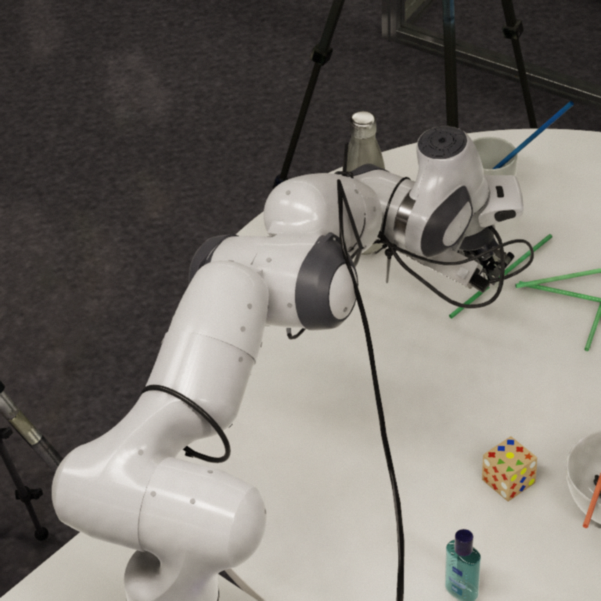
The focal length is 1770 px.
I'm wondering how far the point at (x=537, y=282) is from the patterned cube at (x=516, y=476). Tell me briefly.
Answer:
Close to 0.43 meters.
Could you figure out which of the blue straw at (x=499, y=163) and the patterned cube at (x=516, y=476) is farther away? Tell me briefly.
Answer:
Probably the blue straw.
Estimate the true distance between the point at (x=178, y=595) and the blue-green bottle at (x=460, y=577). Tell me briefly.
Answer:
Approximately 0.43 meters.
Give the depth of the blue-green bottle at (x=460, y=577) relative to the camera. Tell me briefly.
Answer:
About 2.31 meters.
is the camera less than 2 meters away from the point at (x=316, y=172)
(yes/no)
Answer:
No
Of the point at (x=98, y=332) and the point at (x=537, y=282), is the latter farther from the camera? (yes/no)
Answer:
No
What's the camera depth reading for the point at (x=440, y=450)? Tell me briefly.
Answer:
2.54 meters, roughly.
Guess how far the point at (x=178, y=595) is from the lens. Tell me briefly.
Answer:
Somewhere near 2.05 meters.
